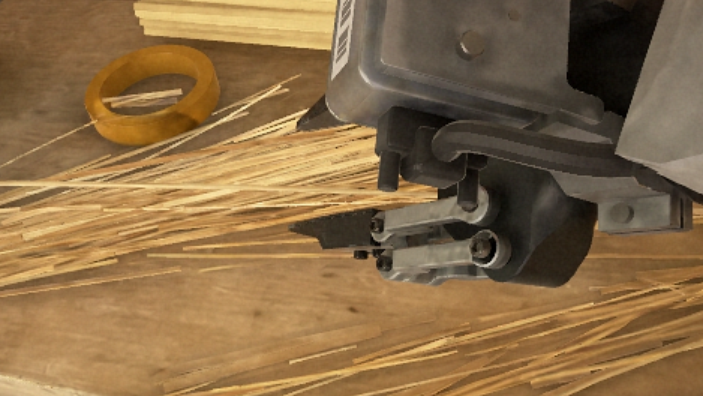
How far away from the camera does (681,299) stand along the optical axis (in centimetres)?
39.8

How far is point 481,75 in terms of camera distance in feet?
0.478

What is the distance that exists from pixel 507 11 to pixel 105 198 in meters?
0.397

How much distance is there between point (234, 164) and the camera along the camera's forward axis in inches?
19.91

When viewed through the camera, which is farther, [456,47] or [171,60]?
[171,60]

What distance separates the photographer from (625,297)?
409mm

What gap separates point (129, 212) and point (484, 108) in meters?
0.377

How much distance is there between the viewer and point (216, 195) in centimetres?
48.8

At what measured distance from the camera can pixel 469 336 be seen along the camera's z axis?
1.324 feet

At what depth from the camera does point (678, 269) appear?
412 millimetres

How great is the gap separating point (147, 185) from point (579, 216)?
194 millimetres

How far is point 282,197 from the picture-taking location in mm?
492

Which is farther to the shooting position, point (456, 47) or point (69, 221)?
point (69, 221)

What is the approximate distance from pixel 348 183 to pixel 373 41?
1.151 feet

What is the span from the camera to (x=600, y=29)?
172mm

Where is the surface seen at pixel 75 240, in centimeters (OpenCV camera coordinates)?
(-17.7, 2.7, 46.9)

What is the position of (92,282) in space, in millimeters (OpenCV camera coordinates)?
(-161, 53, 454)

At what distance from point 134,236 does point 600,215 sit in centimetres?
36.6

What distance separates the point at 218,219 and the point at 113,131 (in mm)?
132

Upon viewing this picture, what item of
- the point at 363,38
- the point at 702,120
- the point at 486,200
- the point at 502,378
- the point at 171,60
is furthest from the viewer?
the point at 171,60

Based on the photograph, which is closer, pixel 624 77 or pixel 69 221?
pixel 624 77

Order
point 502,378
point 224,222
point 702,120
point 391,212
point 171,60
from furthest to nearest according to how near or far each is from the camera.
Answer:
1. point 171,60
2. point 224,222
3. point 502,378
4. point 391,212
5. point 702,120

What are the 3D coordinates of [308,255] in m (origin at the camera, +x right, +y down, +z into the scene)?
(-0.027, 0.036, 0.456)
